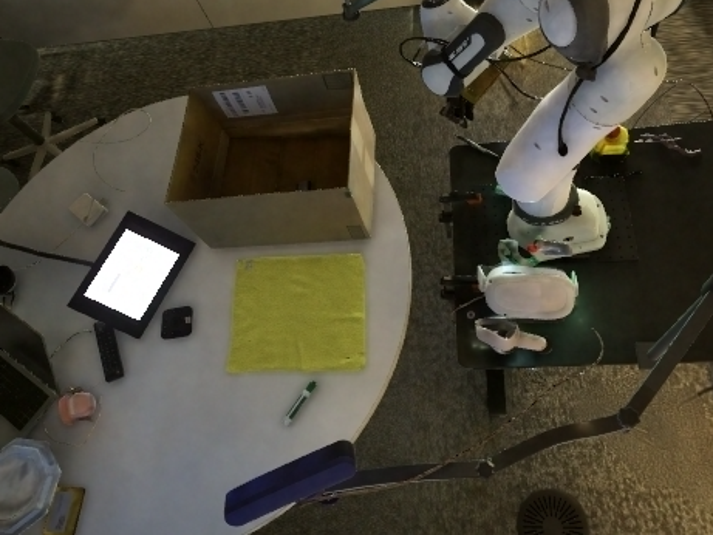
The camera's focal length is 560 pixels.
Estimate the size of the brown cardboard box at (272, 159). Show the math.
Real size ≈ 52.6 cm
Opposite edges: (173, 165), (373, 153)
Size in the image = √((373 - 173)² + (165 - 153)²) = 200 px
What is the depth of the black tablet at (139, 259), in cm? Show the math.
Real size ≈ 29.9 cm
Opposite edges: (103, 322), (160, 225)
Size in the image = √((160 - 103)² + (322 - 225)²) = 113 px
Distance = focal length · real size / size in the image = 560 · 29.9 / 113 = 148.2 cm
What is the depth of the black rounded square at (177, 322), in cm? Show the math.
Real size ≈ 8.4 cm
Opposite edges: (177, 308), (177, 338)
Size in the image = 338 - 308 = 30 px
Distance = focal length · real size / size in the image = 560 · 8.4 / 30 = 156.8 cm
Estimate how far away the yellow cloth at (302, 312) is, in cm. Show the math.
Real size ≈ 36.0 cm
Opposite edges: (232, 314), (364, 311)
Size in the image = √((364 - 232)² + (314 - 311)²) = 132 px
Distance = focal length · real size / size in the image = 560 · 36.0 / 132 = 152.7 cm
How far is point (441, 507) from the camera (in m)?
1.872
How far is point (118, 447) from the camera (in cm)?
139.0
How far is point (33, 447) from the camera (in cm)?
135.6
